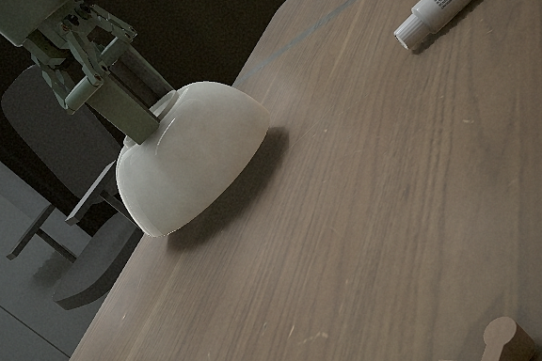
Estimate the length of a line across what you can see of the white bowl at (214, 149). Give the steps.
Real size ≈ 12.7 cm
Edges: (127, 209), (243, 93)
Apparent size = √((243 - 127)² + (209 - 93)²) = 164 px
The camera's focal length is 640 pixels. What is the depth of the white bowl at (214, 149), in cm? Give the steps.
Depth = focal length × real size / apparent size = 640 × 12.7 / 164 = 49.6 cm
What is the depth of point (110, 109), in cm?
46.2
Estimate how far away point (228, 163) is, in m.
0.46
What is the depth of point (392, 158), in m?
0.36
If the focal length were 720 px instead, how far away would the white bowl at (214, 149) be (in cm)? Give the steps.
Depth = focal length × real size / apparent size = 720 × 12.7 / 164 = 55.8 cm
